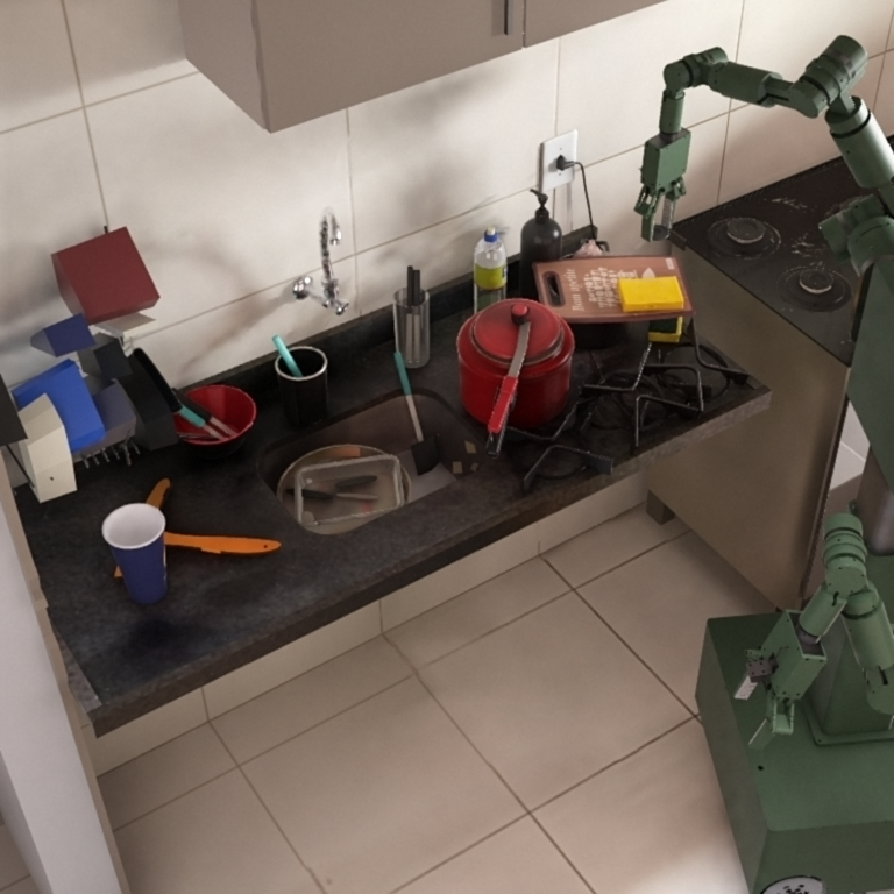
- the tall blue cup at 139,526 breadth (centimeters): 9
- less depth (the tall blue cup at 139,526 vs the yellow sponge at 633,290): tall blue cup
